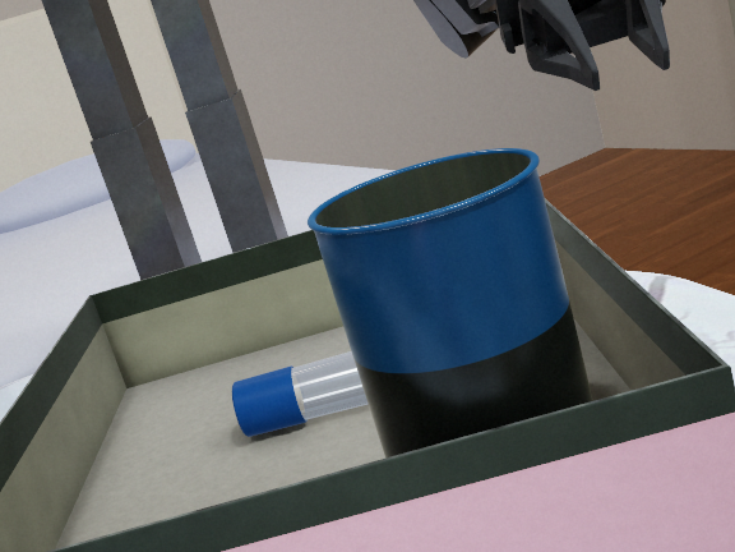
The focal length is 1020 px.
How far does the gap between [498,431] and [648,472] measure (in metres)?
0.042

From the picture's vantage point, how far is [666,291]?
18.81 inches

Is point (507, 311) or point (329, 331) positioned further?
point (329, 331)

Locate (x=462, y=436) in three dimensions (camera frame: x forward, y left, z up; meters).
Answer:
(0.280, -0.026, -0.044)

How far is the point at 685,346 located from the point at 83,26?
0.743 m

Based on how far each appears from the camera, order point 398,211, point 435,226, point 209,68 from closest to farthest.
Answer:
point 435,226 → point 398,211 → point 209,68

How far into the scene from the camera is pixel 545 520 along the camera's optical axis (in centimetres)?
27.4

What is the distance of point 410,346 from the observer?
0.900ft

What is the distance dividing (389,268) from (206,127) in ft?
2.272

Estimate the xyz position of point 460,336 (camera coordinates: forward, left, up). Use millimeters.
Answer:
(270, -24, -16)

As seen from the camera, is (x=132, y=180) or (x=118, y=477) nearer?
(x=118, y=477)

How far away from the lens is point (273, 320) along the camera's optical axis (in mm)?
554

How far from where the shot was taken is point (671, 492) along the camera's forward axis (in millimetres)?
273

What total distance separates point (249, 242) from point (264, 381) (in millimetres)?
531

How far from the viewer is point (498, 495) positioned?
271mm

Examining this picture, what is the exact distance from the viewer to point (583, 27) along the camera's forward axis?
627 millimetres

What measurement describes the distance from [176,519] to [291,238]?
0.285 metres

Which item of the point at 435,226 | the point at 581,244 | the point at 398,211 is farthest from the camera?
the point at 581,244

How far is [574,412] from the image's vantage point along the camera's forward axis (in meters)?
0.266

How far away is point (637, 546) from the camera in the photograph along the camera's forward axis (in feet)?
0.910

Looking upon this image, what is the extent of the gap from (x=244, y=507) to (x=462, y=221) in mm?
95

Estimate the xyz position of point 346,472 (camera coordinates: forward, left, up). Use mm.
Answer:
(268, 6, -52)
